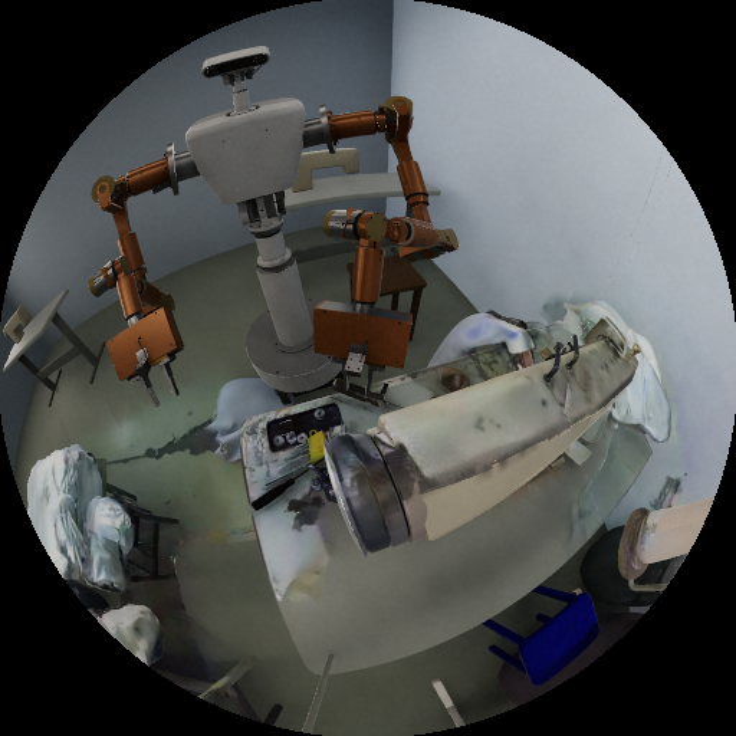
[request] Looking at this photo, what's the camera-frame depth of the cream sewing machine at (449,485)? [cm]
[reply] 19.3cm
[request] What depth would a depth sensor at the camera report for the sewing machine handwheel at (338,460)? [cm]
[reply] 20.4cm
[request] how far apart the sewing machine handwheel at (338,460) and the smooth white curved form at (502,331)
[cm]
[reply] 53.3cm
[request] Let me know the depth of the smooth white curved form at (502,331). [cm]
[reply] 56.4cm
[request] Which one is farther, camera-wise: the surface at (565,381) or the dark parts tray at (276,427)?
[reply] The dark parts tray at (276,427)
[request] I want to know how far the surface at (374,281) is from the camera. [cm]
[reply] 35.7cm
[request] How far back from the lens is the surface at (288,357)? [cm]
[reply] 115.7cm
